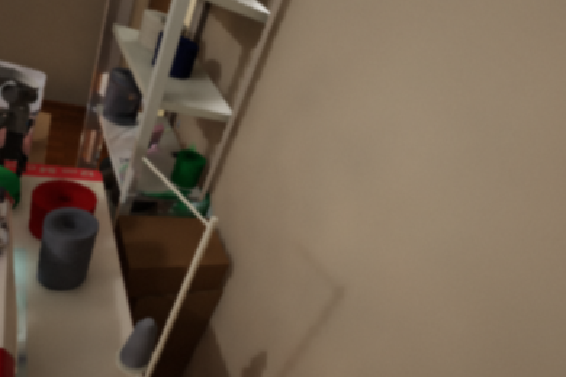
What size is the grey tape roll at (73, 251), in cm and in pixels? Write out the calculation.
Actual size ≈ 23.4 cm
Edges: (57, 291), (74, 207)
Apparent size = √((74 − 57)² + (291 − 207)²) = 86 px
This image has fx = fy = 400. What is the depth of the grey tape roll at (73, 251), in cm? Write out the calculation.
Distance = focal length × actual size / apparent size = 400 × 23.4 / 86 = 108.8 cm
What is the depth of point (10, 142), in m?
1.268
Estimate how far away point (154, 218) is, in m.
1.503
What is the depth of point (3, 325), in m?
0.751
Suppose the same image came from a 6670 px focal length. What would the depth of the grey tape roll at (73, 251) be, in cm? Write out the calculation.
Distance = focal length × actual size / apparent size = 6670 × 23.4 / 86 = 1814.9 cm
